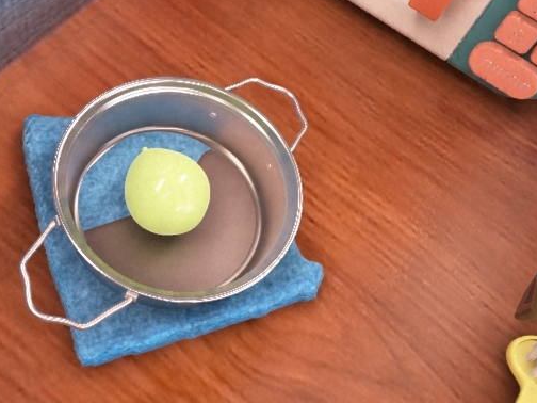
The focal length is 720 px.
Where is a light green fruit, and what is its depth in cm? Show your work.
Location: (179, 196)
Edges: (125, 182), (208, 203)
Span in the image = √((208 - 125)² + (203 - 182)²) = 86 px
True span ≈ 3.5 cm
Distance = focal length × true span / span in the image = 720 × 3.5 / 86 = 29.3 cm
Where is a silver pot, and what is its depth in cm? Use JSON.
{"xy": [263, 225], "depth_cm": 32.3}
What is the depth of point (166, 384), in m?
0.286
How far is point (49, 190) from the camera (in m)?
0.304
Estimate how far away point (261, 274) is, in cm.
27.9
